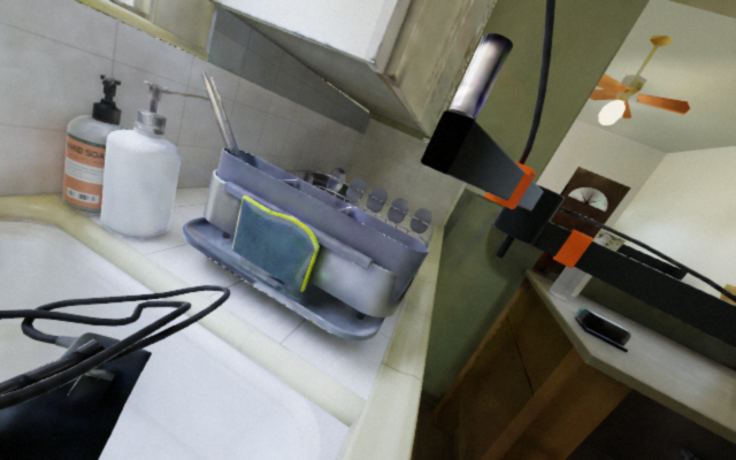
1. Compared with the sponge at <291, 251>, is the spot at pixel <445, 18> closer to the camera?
no
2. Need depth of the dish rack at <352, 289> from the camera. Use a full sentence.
The camera's distance to the dish rack at <352, 289> comes out to 329 millimeters.
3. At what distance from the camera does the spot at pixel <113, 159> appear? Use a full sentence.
The spot at pixel <113, 159> has a depth from the camera of 335 millimeters.
